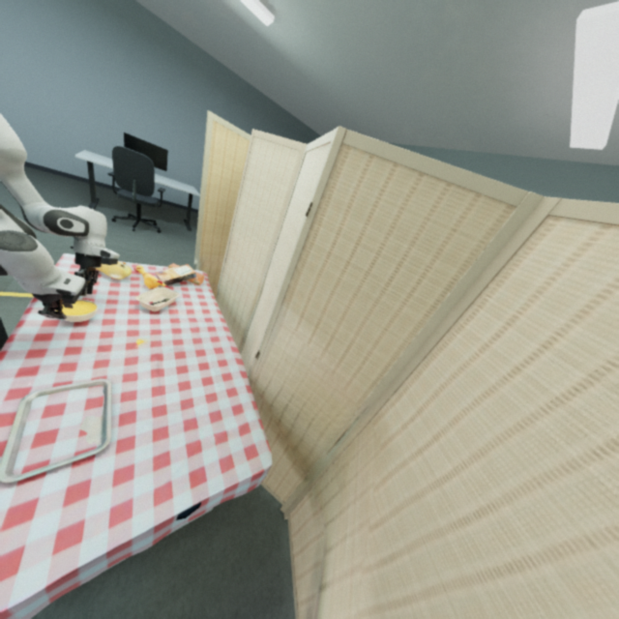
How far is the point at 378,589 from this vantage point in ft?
1.87

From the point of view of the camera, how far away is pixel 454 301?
546mm

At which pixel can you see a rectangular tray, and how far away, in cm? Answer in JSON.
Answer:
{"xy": [91, 426], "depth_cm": 59.1}

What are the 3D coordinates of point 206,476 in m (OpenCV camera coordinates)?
(-0.297, 0.482, 0.594)

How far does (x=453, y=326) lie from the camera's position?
1.792 ft

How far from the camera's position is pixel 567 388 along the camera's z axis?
349 millimetres

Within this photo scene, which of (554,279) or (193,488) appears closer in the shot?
(554,279)

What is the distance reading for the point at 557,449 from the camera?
0.34 meters

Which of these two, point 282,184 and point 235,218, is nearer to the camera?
point 282,184

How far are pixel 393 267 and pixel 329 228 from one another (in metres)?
0.23

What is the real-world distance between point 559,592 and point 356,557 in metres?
0.56

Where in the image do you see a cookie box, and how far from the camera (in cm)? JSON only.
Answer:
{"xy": [166, 279], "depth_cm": 121.9}

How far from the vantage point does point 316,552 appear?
843 millimetres

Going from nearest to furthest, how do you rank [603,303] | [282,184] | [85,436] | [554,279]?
[603,303] < [554,279] < [85,436] < [282,184]

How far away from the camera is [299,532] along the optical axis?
99.3 centimetres

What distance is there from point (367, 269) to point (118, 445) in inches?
34.43

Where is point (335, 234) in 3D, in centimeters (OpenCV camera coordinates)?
(8.0, -23.3, 64.0)

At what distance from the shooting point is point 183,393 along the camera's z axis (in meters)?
0.77

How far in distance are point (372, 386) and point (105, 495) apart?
0.77 metres
